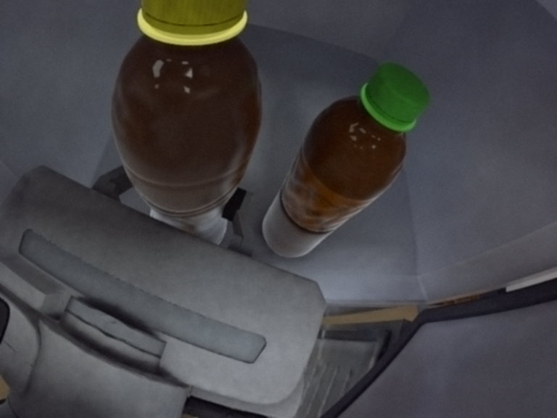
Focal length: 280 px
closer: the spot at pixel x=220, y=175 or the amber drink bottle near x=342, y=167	spot at pixel x=220, y=175
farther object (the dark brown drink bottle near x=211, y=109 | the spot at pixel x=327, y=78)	spot at pixel x=327, y=78
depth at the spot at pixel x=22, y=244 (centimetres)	10.7
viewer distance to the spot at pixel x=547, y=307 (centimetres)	14.0
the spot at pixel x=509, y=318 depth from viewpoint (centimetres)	17.2
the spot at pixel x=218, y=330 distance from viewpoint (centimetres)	12.6
